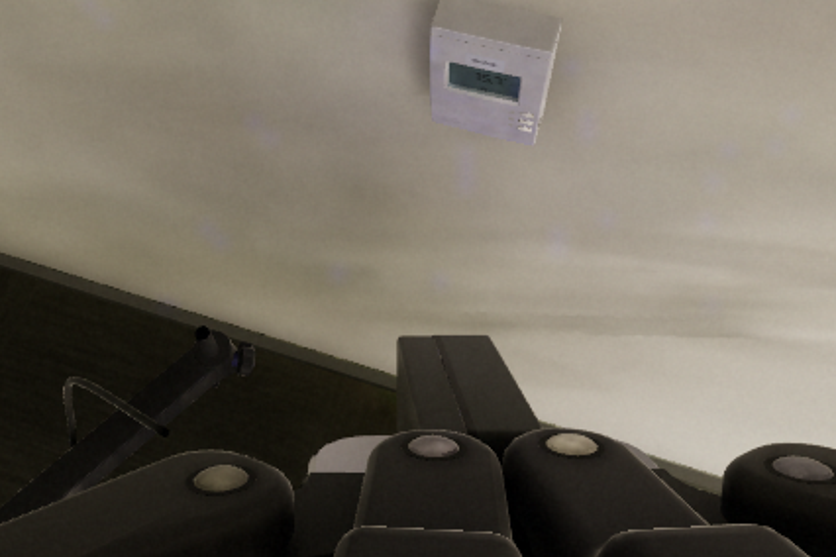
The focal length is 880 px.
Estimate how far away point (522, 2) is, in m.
0.524
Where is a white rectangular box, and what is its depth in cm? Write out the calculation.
Position in the image: (481, 51)
Edge pixels: (430, 57), (549, 82)
Size in pixels = √((549 − 430)² + (82 − 57)²) = 122 px
True size ≈ 7.5 cm
Distance from the camera = focal length × true size ÷ size in pixels = 880 × 7.5 ÷ 122 = 54.1 cm
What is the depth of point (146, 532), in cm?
6.4
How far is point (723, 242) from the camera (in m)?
0.699
